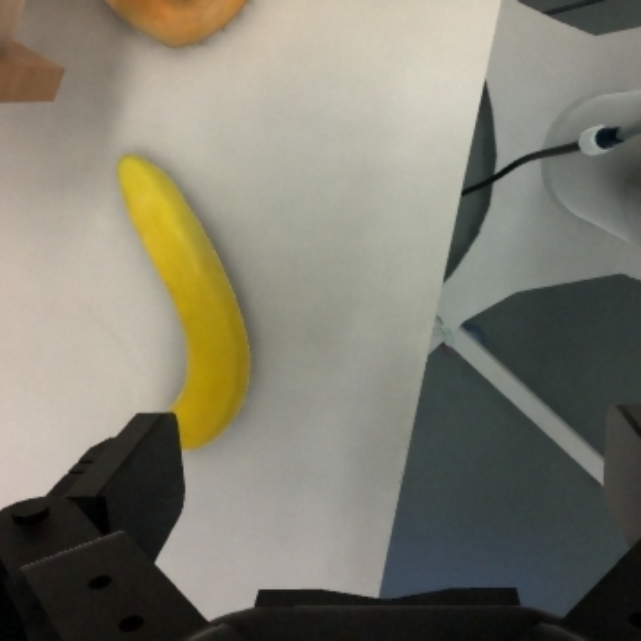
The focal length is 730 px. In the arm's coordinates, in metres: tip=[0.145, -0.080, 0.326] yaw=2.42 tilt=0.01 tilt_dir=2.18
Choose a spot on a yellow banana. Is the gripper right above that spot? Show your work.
Yellow banana: pixel (155, 219)
Going straight down, the gripper lands at: (388, 228)
Offset right in the picture ≈ -0.135 m
Offset up in the picture ≈ 0.014 m
Picture right, in the arm's axes = (cos(yaw), sin(yaw)) = (cos(2.42), sin(2.42)) = (-0.751, 0.661)
Picture up, in the arm's axes = (-sin(yaw), cos(yaw)) = (-0.661, -0.751)
Move = offset right · picture right + offset up · picture up = -0.135 · (-0.751, 0.661) + 0.014 · (-0.661, -0.751) = (0.092, -0.100) m
Target = tip + move = (0.145, -0.080) + (0.092, -0.100) = (0.237, -0.180) m
Distance to move = √(0.092² + (-0.100)²) = 0.136 m
Lined up (within 0.02 m)? 0.136 ≥ 0.02, so no
